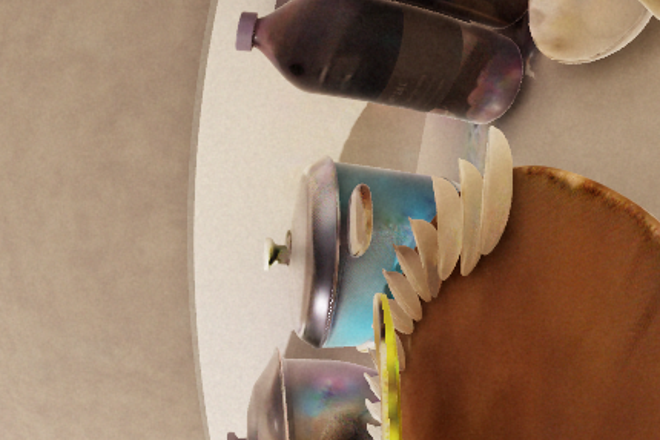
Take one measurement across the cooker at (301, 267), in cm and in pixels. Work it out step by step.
Physical span: about 20.9 cm
Endpoints: (301, 173), (301, 340)
Apparent span = 340 - 173 = 167 px
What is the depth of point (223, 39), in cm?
52.0
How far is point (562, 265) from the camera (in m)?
0.181
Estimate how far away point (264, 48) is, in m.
0.361
